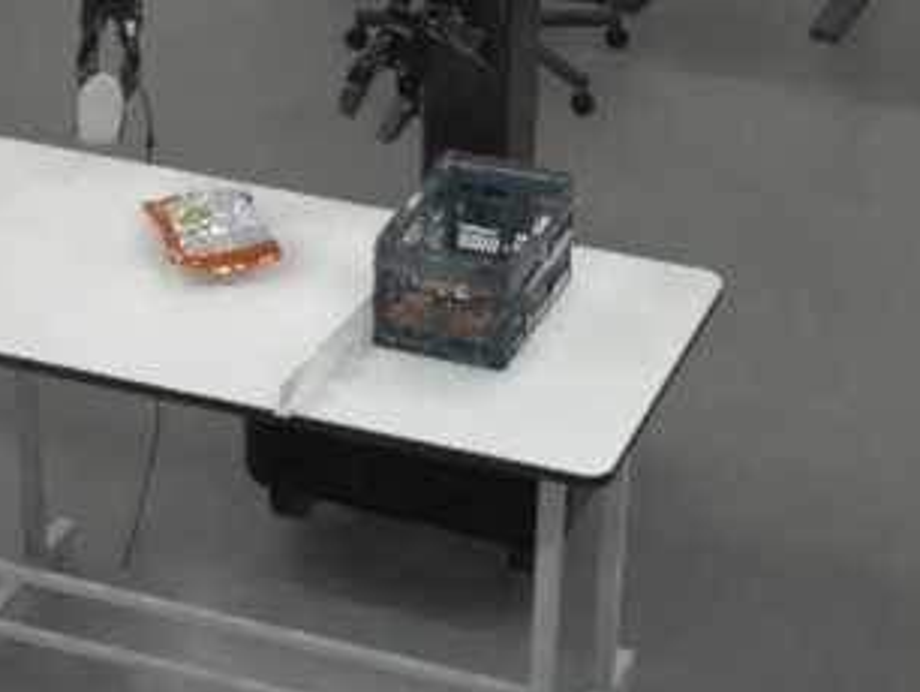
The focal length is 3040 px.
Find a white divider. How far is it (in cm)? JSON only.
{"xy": [350, 332], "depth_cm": 422.7}
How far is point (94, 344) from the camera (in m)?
4.213
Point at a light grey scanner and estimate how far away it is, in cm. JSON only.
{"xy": [94, 115], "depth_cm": 441.5}
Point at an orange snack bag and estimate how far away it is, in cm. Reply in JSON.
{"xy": [205, 218], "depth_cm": 441.3}
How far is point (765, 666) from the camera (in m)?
4.923
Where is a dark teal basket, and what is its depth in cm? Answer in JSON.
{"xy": [404, 335], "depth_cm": 425.3}
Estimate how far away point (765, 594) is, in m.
5.096
